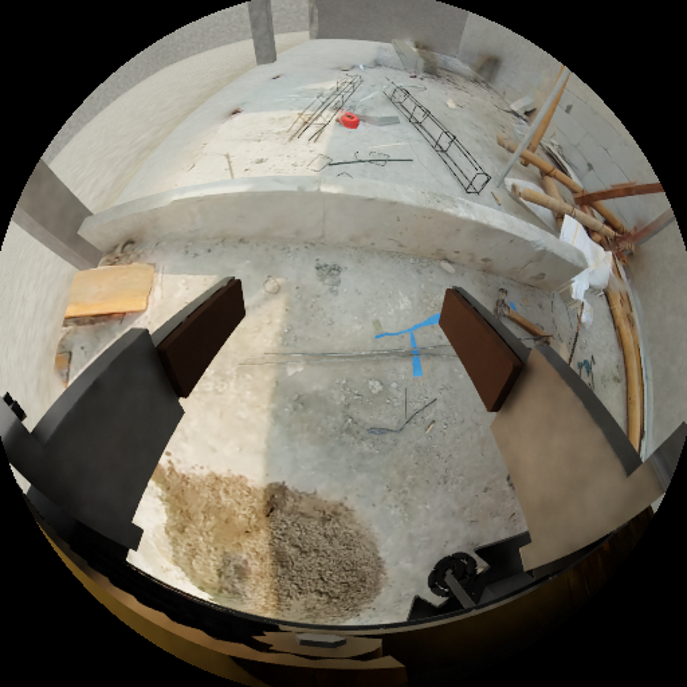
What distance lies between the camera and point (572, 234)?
609mm

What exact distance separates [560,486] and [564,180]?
1564 mm

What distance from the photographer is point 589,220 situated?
587 mm

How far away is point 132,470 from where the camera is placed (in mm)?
31

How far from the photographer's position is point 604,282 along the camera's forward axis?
2.069 ft

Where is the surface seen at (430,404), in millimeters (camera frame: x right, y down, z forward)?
(206, 146, 547)

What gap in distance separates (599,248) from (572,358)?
62.5 cm

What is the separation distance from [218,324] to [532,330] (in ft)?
2.607

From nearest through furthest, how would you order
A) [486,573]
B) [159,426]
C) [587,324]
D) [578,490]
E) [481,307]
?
[578,490]
[159,426]
[481,307]
[486,573]
[587,324]

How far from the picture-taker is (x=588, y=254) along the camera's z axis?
2.006 ft

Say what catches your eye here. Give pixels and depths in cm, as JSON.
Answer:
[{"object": "bamboo scaffolding", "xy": [560, 211], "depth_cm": 61.9}, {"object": "grey bar", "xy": [510, 164], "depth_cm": 64.6}, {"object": "bamboo poles", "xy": [620, 337], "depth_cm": 58.3}]

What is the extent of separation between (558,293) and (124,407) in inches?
41.79

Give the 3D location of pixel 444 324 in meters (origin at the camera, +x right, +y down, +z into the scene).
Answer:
(0.037, -0.007, 0.083)

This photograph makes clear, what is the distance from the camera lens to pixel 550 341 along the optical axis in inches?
22.71

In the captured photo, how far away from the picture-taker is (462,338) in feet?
0.226

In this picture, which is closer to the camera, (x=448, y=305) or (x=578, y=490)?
(x=578, y=490)

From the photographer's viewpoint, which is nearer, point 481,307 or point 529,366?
point 529,366

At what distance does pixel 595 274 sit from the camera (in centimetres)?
61.8
